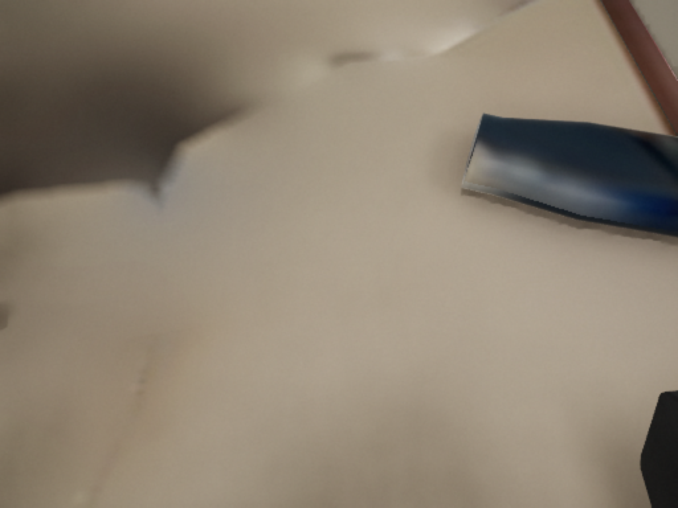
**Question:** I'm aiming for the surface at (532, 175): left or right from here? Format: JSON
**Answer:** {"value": "right"}

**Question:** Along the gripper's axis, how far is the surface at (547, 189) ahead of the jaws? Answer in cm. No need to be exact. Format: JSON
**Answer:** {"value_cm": 7}

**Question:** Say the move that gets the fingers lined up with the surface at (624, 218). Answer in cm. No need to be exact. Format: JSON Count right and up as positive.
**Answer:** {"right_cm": 7, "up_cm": 0}

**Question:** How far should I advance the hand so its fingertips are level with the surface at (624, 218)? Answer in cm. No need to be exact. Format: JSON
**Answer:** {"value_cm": 6}

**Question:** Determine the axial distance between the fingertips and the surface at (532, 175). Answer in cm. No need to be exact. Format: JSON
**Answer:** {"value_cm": 7}

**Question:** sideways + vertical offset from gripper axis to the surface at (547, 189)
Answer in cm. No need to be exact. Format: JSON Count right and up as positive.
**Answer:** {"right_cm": 5, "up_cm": 1}

